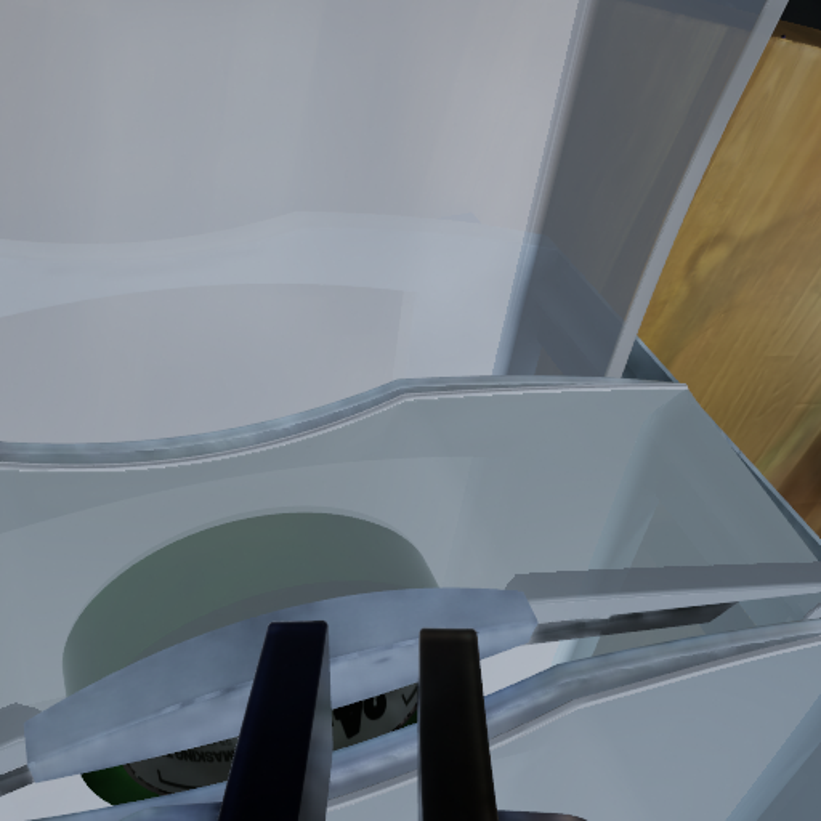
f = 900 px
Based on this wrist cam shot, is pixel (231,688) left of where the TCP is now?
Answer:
yes
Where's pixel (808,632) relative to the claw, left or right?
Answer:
Right.
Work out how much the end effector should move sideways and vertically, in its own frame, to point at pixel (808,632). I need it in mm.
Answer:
To line the gripper up with pixel (808,632) in its own frame, it should move 83 mm to the right and 33 mm down.
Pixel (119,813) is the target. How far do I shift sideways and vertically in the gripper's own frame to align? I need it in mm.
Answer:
The sideways and vertical offset from the gripper's axis to pixel (119,813) is 37 mm to the left and 28 mm down.
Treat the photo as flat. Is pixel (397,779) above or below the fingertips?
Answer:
Pixel (397,779) appears below the fingertips in the photo.
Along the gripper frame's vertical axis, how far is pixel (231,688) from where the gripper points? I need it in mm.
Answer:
The up/down offset of pixel (231,688) from the tool axis, in the gripper frame, is 14 mm down.
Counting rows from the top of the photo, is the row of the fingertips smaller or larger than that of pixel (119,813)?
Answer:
The row number is smaller for the fingertips.
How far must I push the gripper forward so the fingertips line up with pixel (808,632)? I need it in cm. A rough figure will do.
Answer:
Approximately 6 cm.
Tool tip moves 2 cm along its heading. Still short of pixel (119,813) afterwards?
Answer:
no
